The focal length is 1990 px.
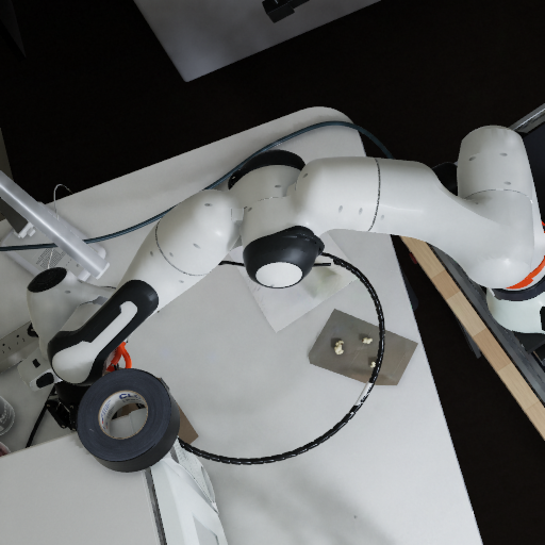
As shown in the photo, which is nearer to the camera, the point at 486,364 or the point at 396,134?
the point at 486,364

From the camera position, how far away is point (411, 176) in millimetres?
2905

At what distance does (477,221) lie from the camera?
2.901 m

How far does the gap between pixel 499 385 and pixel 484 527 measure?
29.8 centimetres

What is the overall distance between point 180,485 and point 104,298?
1.093 feet

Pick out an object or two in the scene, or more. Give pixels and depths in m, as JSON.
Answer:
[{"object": "blue grey power cable", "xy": [363, 131], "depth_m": 3.512}, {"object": "black tape", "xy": [127, 450], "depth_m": 3.005}]

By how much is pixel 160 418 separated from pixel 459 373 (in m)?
1.208

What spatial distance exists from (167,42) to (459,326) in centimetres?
88.7

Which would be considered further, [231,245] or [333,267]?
[333,267]

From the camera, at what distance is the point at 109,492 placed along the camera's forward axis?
119.83 inches

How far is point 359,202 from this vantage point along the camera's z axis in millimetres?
2884

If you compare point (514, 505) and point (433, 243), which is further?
point (514, 505)

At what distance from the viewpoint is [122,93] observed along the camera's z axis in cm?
456.8

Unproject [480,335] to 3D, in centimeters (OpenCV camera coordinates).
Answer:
(34.8, 10.6, 332.7)

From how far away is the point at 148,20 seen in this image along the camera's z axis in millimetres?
4166

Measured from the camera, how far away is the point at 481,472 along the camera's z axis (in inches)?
157.25

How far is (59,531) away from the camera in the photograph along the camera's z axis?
3.040 meters

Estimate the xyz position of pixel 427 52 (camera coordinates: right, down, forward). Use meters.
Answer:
(0.342, -0.486, 4.402)
